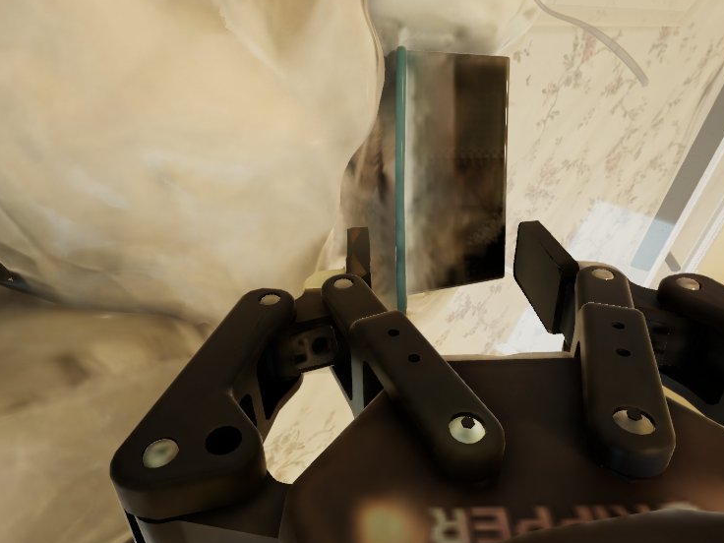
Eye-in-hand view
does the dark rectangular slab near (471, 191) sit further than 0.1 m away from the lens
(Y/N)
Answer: Y
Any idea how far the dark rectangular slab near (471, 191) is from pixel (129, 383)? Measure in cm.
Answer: ~13.5 cm
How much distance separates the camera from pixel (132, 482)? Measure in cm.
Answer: ~7.2 cm
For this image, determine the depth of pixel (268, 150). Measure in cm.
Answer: ~15.3 cm
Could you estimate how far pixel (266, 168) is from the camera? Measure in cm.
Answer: ~15.5 cm
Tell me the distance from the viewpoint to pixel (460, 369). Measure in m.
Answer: ~0.095 m
